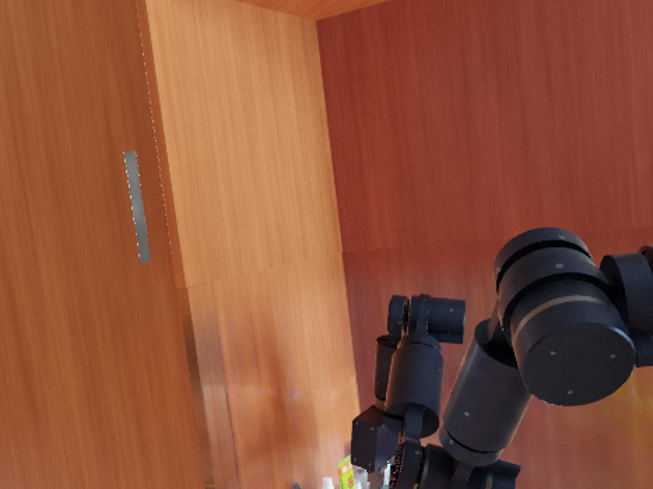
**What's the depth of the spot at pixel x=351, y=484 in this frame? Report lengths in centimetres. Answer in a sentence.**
The spot at pixel x=351, y=484 appears at a camera distance of 126.4 cm.

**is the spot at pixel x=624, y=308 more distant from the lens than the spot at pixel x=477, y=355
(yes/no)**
No

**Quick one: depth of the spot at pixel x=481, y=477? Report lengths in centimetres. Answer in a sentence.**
The depth of the spot at pixel x=481, y=477 is 89.2 cm.

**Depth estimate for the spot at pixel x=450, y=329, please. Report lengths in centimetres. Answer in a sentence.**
The spot at pixel x=450, y=329 has a depth from the camera of 109.9 cm.

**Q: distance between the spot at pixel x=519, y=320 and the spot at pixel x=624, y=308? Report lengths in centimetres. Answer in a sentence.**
The spot at pixel x=624, y=308 lies at a distance from the spot at pixel x=519, y=320 of about 8.9 cm.

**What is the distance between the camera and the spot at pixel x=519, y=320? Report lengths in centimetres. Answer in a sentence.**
Measured from the camera, the spot at pixel x=519, y=320 is 66.9 cm away.

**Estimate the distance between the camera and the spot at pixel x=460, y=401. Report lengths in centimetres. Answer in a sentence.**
The z-distance from the camera to the spot at pixel x=460, y=401 is 82.5 cm.

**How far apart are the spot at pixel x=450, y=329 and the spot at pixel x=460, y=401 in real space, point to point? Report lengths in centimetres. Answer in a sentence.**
As the crow flies, the spot at pixel x=450, y=329 to the spot at pixel x=460, y=401 is 28.0 cm.

